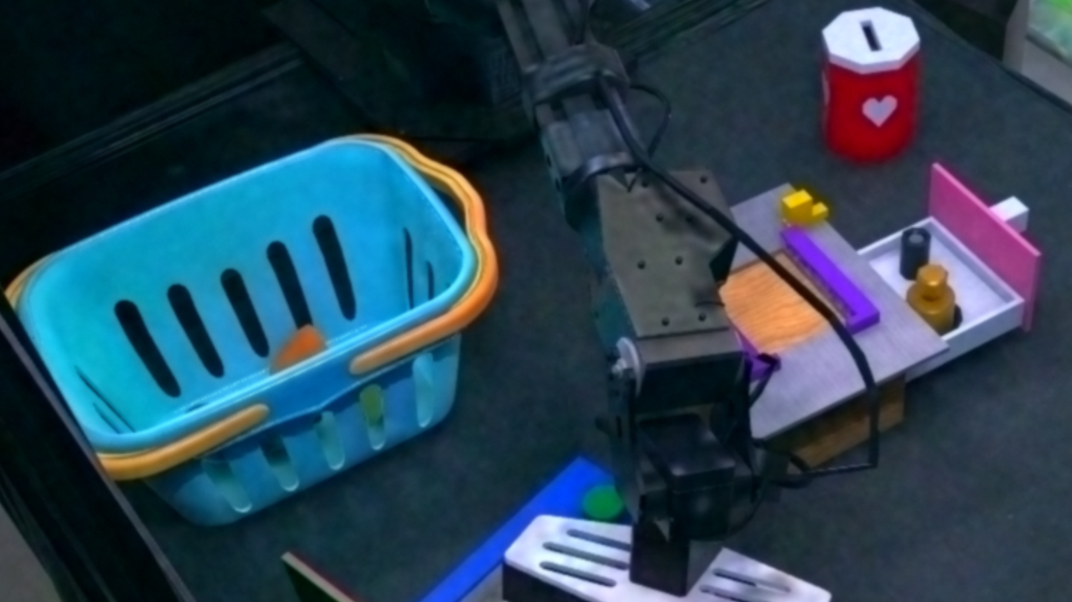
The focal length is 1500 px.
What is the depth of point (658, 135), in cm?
73.5
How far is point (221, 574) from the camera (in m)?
0.888
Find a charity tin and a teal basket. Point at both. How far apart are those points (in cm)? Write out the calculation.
Charity tin: pixel (876, 124), depth ~ 107.1 cm
Teal basket: pixel (90, 342), depth ~ 91.2 cm
Difference across the image ~ 52.3 cm
Depth difference = 107.1 - 91.2 = 15.9 cm
Total distance = sqrt(difference across the image**2 + depth difference**2) = sqrt(52.3**2 + 15.9**2) = 54.7 cm
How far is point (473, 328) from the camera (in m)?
1.009
